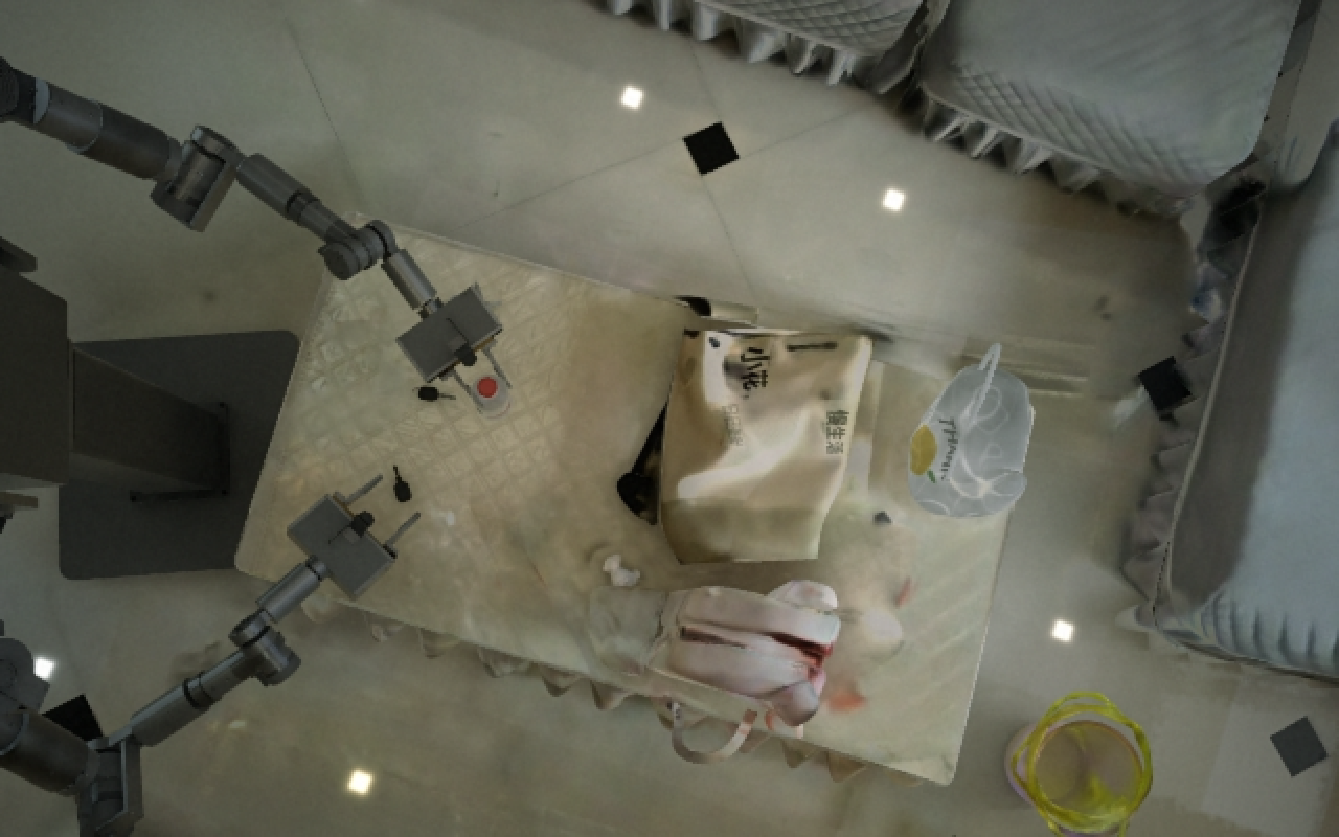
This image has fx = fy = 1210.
length (the translucent plastic bag @ x=992, y=411): 0.9 feet
the translucent plastic bag @ x=992, y=411 span across: 0.6 feet
estimated width of the beige bag @ x=783, y=476: 1.1 feet
